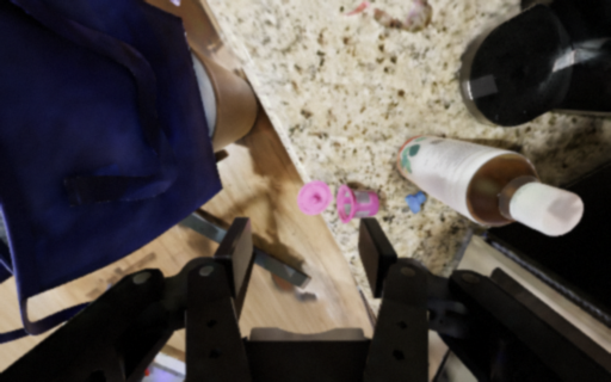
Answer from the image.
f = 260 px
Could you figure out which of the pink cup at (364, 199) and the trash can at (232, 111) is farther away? the trash can
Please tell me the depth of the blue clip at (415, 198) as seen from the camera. approximately 14.7 inches
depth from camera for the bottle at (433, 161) approximately 10.7 inches
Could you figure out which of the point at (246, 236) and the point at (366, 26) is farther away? the point at (366, 26)
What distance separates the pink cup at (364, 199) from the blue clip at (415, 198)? approximately 3.3 inches
